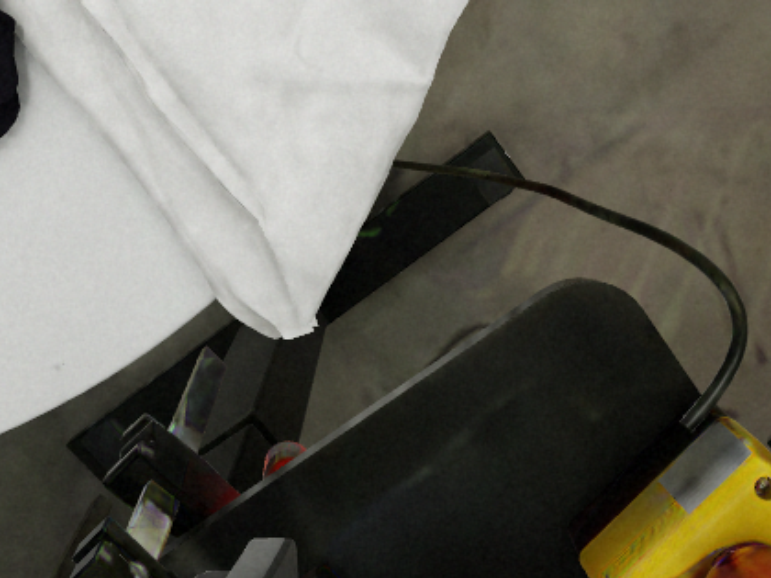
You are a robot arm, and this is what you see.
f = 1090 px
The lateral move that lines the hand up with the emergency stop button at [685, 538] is 2.1 inches right.
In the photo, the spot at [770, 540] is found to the right of the gripper.
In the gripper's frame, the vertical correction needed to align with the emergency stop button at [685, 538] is 2.9 inches down.
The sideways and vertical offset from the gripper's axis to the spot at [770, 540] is 3.3 inches right and 3.0 inches down.
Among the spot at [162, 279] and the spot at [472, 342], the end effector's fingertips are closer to the spot at [472, 342].
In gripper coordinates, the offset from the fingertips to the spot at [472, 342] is 0.8 inches left, 0.6 inches down and 9.3 inches forward.
